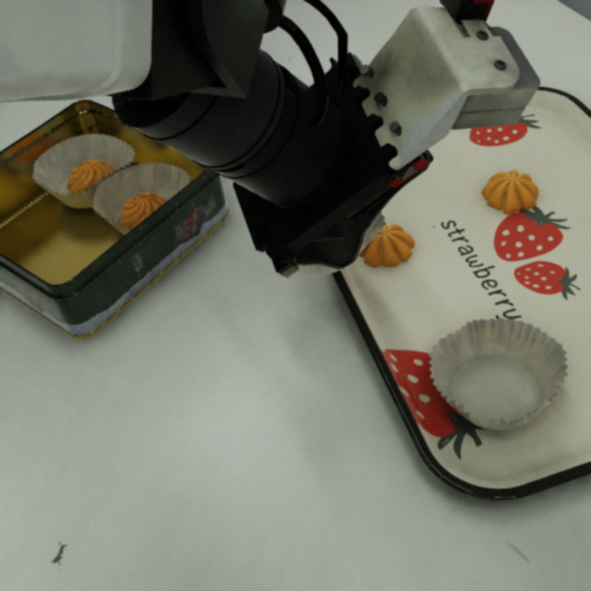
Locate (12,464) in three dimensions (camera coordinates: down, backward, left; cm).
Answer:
(10.9, -47.7, 18.2)

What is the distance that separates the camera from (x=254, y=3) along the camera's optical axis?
0.261 meters

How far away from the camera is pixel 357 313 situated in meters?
0.510

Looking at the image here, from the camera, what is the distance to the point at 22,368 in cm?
53.0

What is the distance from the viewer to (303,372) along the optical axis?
50.4cm

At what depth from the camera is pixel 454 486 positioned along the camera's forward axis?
41.8cm

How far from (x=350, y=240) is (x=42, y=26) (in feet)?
0.959

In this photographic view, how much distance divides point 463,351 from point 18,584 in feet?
0.989

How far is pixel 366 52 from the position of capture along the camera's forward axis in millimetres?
773

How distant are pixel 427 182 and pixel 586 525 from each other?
306mm

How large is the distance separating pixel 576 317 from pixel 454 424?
4.86 inches

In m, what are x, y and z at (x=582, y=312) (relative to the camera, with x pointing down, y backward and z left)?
(0.012, -0.510, -0.197)

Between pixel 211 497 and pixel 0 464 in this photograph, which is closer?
pixel 211 497

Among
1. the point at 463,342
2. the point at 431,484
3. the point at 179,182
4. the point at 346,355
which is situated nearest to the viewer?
the point at 431,484

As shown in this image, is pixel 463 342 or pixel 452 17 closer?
pixel 452 17

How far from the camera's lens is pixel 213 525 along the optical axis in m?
0.436

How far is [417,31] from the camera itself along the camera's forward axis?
34.1 cm
